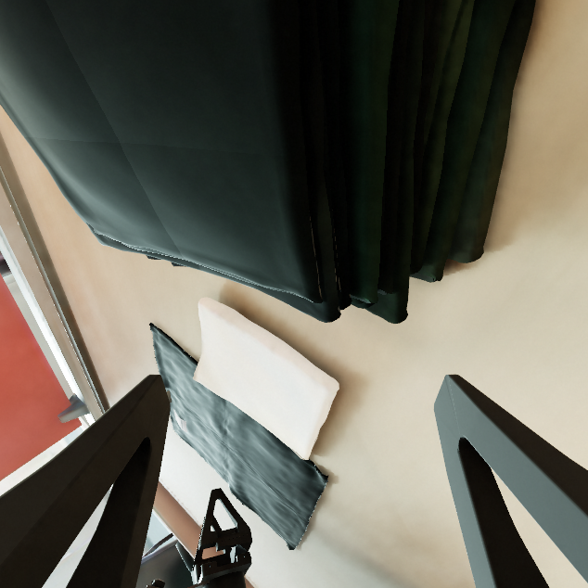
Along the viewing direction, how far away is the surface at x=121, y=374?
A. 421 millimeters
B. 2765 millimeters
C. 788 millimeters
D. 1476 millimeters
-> C
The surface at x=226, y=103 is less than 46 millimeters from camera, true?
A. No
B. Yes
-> A
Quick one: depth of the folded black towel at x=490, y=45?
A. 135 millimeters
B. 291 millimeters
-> A
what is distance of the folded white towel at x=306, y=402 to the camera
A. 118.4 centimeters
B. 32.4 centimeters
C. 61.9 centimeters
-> B
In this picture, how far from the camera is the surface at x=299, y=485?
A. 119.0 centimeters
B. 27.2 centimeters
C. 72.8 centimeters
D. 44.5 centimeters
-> D
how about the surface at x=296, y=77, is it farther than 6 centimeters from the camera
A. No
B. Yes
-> B
